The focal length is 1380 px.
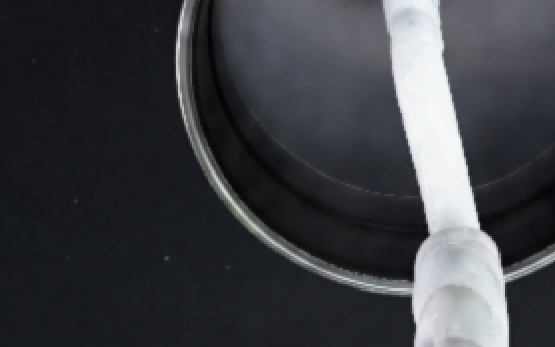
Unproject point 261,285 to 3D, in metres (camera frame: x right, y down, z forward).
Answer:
(-0.006, 0.041, 0.507)

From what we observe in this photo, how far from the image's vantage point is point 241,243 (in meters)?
0.501

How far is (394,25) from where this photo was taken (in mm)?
223

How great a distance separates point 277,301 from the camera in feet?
1.672

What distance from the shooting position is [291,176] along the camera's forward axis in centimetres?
26.7

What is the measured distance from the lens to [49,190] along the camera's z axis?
49.9 centimetres

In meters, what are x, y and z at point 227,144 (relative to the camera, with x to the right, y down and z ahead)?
(-0.009, -0.005, 0.250)

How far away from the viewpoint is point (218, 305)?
0.512 metres

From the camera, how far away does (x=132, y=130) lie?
0.488 m

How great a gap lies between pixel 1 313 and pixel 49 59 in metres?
0.102

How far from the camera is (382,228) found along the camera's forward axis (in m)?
0.264

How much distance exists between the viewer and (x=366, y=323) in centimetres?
51.1

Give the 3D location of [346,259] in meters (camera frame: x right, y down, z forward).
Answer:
(0.012, 0.016, 0.249)
